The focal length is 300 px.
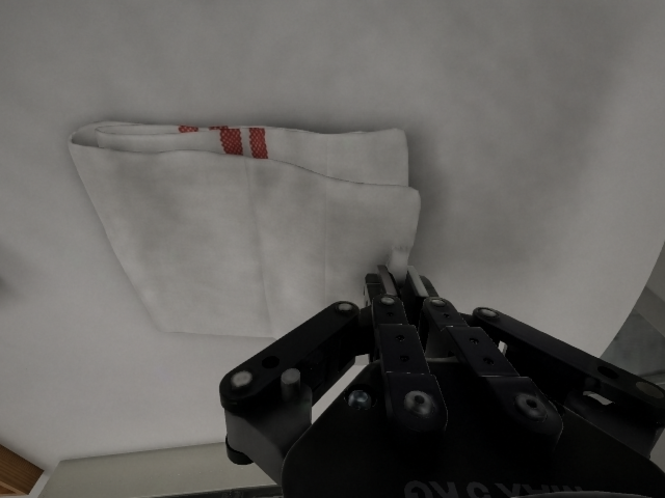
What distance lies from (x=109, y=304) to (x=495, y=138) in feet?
0.879

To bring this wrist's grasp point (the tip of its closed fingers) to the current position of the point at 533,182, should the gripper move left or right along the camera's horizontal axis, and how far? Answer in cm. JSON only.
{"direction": "right", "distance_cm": 7.9}

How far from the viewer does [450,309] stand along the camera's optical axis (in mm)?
120

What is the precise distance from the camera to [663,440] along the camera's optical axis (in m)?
0.495

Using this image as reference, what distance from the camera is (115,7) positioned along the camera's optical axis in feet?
0.405

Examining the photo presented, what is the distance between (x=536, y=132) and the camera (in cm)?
15.0

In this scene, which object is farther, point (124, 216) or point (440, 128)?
point (124, 216)

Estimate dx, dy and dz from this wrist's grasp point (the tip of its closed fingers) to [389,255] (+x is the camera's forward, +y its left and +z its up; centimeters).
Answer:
(-1.2, 0.3, 1.5)

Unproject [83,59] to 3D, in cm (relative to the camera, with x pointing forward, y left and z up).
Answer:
(13.4, 10.6, 8.1)

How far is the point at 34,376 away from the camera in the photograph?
27.3cm

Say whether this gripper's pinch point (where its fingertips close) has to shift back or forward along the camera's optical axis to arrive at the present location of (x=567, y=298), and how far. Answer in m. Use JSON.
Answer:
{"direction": "forward", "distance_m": 0.049}

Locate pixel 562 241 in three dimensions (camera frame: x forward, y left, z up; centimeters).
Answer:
(18.8, -14.7, 0.5)

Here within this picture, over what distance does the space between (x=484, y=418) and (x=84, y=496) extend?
1.510 ft

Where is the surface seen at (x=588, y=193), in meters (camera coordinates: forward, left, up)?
(0.169, -0.147, 0.032)

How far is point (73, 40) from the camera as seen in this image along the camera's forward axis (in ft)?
0.426

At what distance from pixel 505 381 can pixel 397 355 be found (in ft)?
0.090

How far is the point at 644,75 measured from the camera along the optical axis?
13.4 cm

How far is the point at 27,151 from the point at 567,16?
0.257 meters

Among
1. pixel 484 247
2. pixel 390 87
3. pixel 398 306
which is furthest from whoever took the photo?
pixel 484 247

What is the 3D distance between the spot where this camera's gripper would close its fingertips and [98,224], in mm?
173

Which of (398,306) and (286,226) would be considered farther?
(286,226)

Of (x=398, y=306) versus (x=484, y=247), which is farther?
(x=484, y=247)

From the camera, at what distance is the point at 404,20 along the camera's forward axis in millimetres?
124

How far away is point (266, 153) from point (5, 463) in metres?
0.488

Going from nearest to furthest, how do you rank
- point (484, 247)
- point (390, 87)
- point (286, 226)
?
point (390, 87), point (286, 226), point (484, 247)

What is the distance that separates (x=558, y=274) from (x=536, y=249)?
32 millimetres

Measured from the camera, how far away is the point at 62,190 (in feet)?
0.557
